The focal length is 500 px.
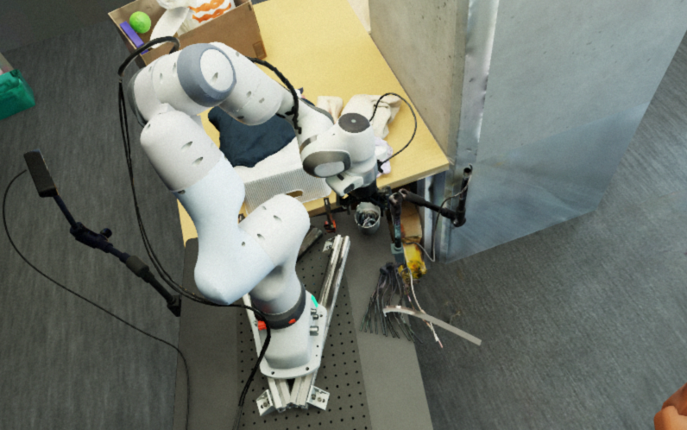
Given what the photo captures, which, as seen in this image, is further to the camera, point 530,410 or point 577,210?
point 577,210

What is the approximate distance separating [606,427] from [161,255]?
205.1 cm

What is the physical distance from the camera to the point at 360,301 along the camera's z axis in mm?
1318

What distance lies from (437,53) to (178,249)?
65.01 inches

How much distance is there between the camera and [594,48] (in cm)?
148.3

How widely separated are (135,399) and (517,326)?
1.62 metres

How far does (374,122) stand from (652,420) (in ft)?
4.78

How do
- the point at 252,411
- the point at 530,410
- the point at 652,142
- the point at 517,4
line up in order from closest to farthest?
the point at 252,411 < the point at 517,4 < the point at 530,410 < the point at 652,142

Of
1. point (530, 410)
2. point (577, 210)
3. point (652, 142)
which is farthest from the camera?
point (652, 142)

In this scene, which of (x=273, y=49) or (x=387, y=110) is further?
(x=273, y=49)

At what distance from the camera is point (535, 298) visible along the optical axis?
214.3cm

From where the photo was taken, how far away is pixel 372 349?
1.24m

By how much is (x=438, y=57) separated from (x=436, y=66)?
0.04 metres

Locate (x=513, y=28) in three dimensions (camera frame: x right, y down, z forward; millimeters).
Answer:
(446, -488, 1320)

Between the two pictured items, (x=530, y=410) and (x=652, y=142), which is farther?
(x=652, y=142)

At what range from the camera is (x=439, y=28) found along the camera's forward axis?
138.2cm

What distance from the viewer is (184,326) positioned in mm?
1336

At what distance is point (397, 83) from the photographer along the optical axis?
6.302 feet

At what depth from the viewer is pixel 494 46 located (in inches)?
52.97

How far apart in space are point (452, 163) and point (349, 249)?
533 mm

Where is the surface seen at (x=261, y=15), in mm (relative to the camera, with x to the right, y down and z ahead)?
(-383, -926, 2296)

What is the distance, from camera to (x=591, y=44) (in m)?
1.47

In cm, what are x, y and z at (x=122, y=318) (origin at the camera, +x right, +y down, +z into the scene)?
(-103.4, 48.3, 232.2)
